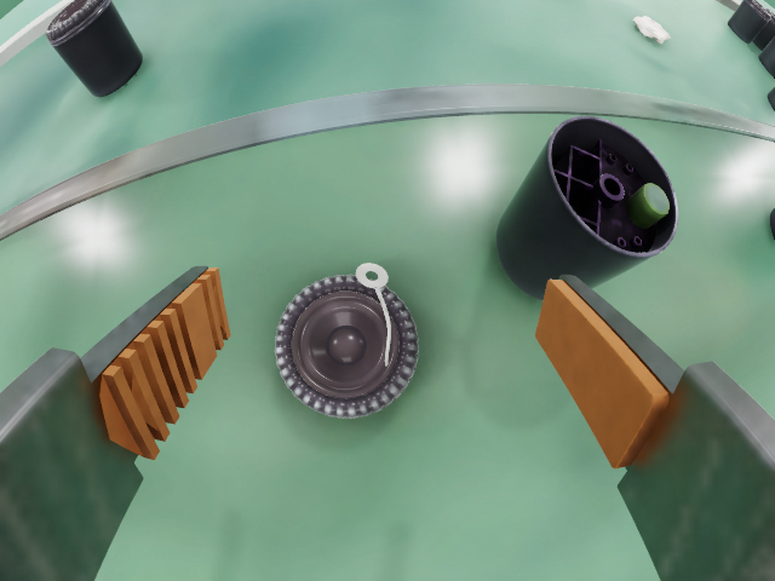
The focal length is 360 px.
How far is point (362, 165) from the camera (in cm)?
19.4
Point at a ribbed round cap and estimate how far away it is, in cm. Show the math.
Position in the image: (362, 327)
Edges: (279, 371), (414, 321)
Size in pixels = sqrt((414 - 279)^2 + (371 - 321)^2) = 144 px
Real size ≈ 5.9 cm
Depth = focal length * real size / size in pixels = 360 * 5.9 / 144 = 14.8 cm
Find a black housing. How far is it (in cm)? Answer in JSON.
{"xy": [561, 207], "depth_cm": 10.9}
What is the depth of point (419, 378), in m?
0.164
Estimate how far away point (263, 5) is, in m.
0.245
